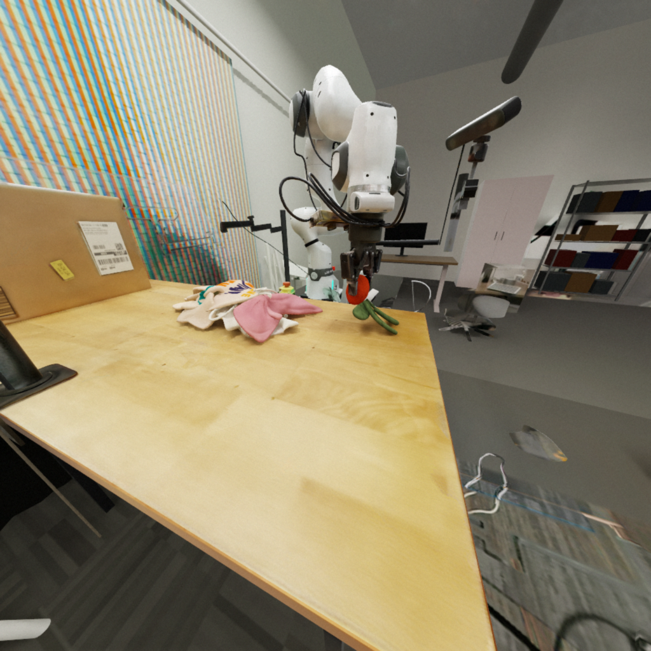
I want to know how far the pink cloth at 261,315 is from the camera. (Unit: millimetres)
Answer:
454 millimeters
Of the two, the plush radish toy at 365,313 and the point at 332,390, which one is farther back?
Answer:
the plush radish toy at 365,313
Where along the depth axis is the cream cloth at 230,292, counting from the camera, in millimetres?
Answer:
521 millimeters
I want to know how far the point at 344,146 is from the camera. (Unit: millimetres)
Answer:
415 millimeters
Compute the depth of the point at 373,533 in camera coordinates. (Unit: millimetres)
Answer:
163 millimeters
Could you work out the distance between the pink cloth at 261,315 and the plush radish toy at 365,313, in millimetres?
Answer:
233 millimeters
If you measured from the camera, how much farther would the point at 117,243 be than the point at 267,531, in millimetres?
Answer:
530 millimeters
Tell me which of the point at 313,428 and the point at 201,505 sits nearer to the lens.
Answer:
the point at 201,505
